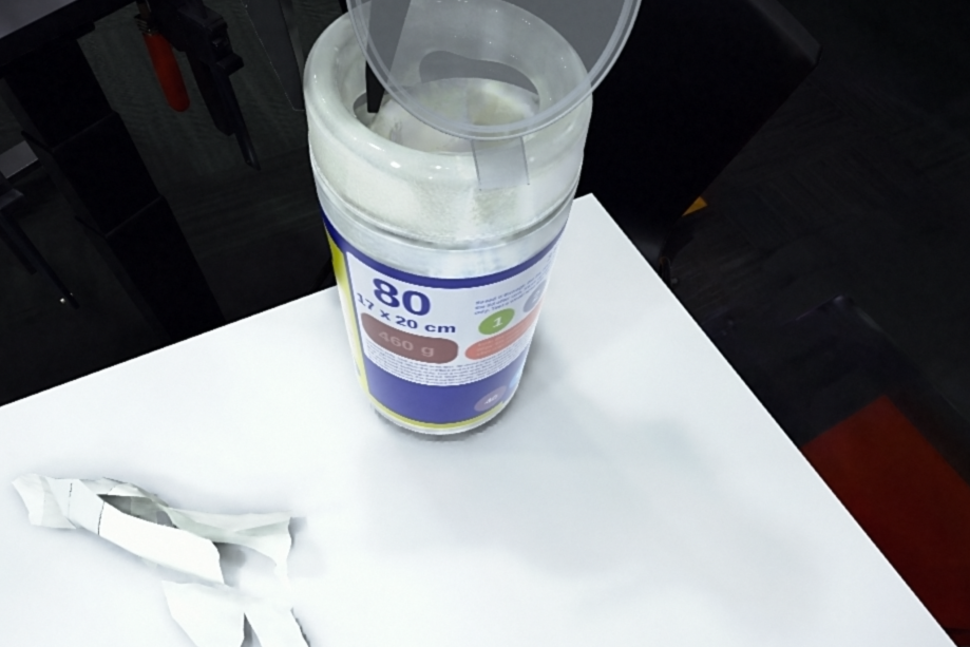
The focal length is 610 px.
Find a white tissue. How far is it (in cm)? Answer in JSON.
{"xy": [113, 514], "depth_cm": 32.2}
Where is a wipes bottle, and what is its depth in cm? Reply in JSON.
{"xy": [460, 315], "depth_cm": 25.9}
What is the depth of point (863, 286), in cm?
147.0
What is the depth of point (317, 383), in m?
0.405
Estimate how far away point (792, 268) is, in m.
1.474
